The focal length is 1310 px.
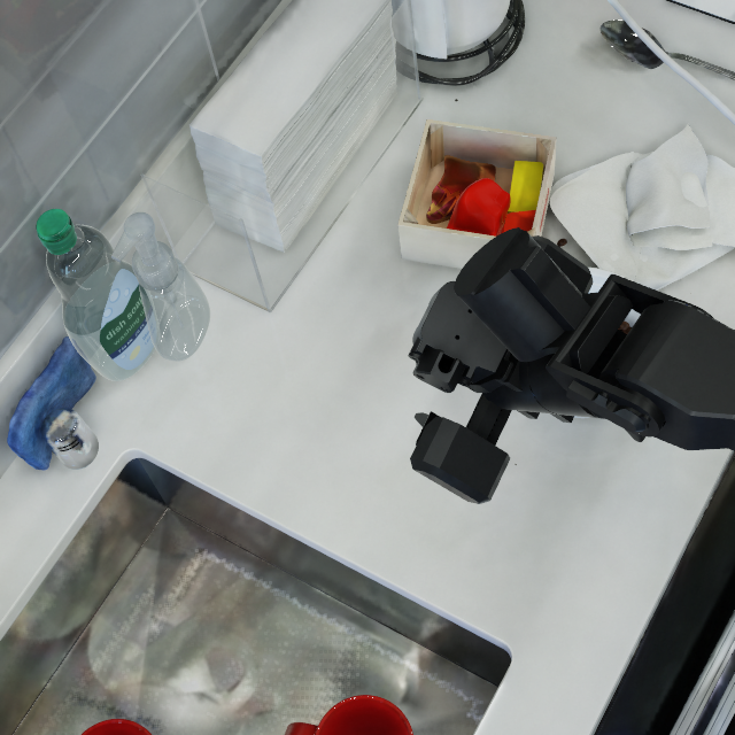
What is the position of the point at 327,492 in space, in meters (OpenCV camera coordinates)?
(-0.036, 0.114, 1.201)

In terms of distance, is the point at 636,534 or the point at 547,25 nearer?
the point at 636,534

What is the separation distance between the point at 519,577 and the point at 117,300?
1.425 ft

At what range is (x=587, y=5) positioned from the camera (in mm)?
1457

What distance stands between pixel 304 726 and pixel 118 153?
0.549 m

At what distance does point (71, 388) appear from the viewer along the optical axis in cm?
123.9

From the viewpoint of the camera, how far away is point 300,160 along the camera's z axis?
1.266 meters

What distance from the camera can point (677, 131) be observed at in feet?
4.473

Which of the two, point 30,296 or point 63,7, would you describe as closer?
point 63,7

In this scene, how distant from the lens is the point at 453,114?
55.10 inches

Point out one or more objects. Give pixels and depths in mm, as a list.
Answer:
- green capped soap bottle (86, 294): 1144 mm
- clear napkin holder (247, 262): 1232 mm
- blue sponge cloth (47, 392): 1203 mm
- clear pump bottle (179, 306): 1214 mm
- white power cable (635, 25): 1302 mm

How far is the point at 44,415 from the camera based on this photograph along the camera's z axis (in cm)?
121.1

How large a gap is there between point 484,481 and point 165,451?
1.419 feet

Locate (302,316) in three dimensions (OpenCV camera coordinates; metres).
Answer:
(-0.064, -0.050, 1.294)

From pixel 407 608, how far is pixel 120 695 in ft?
1.044

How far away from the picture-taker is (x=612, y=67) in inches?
55.58

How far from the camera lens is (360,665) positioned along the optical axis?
1293 mm

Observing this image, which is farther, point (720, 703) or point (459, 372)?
point (720, 703)
